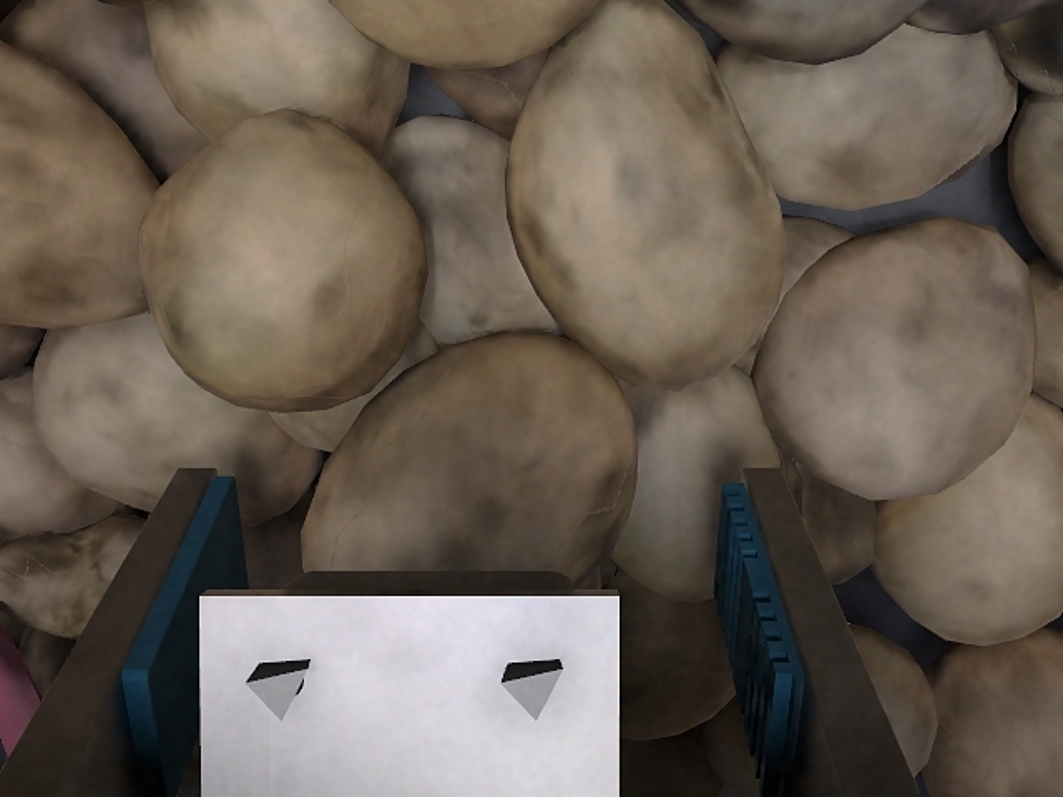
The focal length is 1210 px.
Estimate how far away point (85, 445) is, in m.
0.207
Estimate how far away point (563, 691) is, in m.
0.078
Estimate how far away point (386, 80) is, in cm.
18.9
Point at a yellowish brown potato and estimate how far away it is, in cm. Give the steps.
Position in the image: (278, 226)
Opposite edges: (181, 166), (387, 373)
Apparent span = √((387 − 181)² + (373 − 166)²) = 292 px
Physical span ≈ 4.3 cm
Depth = focal length × physical span / apparent span = 1210 × 4.3 / 292 = 17.8 cm
